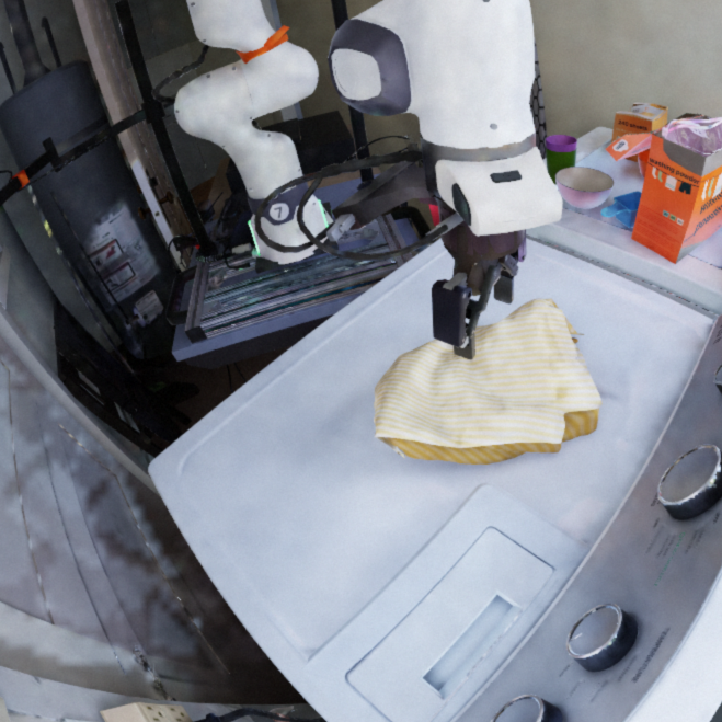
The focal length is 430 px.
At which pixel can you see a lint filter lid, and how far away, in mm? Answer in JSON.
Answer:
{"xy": [430, 668], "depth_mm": 348}

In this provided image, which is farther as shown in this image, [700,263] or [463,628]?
[700,263]

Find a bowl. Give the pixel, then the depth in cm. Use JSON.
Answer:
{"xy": [586, 186], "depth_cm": 78.2}

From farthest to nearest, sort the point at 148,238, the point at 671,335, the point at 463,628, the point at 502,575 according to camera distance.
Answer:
1. the point at 148,238
2. the point at 671,335
3. the point at 502,575
4. the point at 463,628

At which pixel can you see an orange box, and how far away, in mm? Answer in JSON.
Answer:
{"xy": [676, 220], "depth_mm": 553}

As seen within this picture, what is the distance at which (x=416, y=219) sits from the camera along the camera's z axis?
977 mm

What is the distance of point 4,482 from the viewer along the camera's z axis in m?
0.497

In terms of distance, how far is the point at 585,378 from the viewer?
17.16 inches

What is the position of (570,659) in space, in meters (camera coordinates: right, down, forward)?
(0.147, 0.231, 0.248)

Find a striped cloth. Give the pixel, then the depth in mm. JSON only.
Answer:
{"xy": [525, 361], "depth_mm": 455}

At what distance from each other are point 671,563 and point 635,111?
1166mm

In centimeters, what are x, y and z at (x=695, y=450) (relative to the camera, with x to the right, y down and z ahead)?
(28.6, 8.3, 29.2)

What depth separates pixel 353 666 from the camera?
35.3 centimetres

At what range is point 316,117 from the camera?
5.139 feet

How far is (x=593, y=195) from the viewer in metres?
0.699

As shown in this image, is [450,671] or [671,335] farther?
[671,335]

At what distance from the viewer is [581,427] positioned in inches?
17.49

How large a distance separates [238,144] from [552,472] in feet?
2.226

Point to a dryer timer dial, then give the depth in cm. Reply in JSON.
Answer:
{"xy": [697, 466], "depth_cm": 27.0}

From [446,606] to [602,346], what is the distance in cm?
39.8

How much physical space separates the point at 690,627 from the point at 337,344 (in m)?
0.566

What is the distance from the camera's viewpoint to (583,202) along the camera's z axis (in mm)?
721
